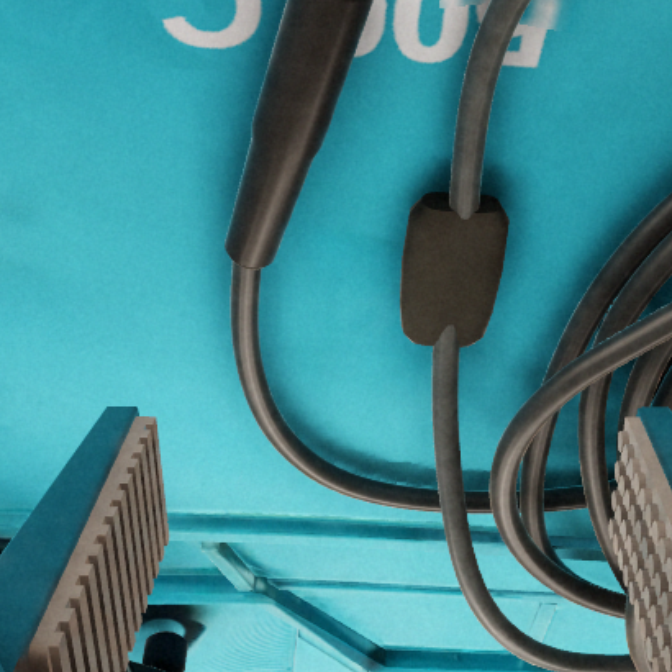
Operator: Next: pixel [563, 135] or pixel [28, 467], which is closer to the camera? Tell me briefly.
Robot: Of pixel [563, 135] and pixel [28, 467], the lower depth value goes to pixel [563, 135].
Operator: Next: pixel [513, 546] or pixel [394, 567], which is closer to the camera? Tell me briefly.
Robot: Of pixel [513, 546] and pixel [394, 567], the lower depth value goes to pixel [513, 546].
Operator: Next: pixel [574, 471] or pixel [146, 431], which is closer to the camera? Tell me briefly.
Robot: Of pixel [574, 471] and pixel [146, 431], the lower depth value goes to pixel [146, 431].
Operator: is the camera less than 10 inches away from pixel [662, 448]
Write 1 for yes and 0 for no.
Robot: 1
